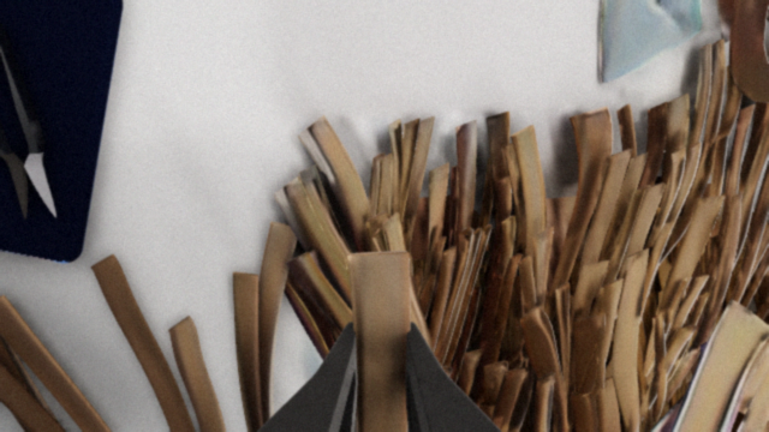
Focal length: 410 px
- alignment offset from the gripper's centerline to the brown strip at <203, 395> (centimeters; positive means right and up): [-13.7, -16.9]
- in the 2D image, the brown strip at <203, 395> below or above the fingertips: below
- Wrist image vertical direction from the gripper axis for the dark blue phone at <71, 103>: up
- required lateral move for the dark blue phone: left
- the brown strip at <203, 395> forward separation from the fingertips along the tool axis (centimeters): 10.4
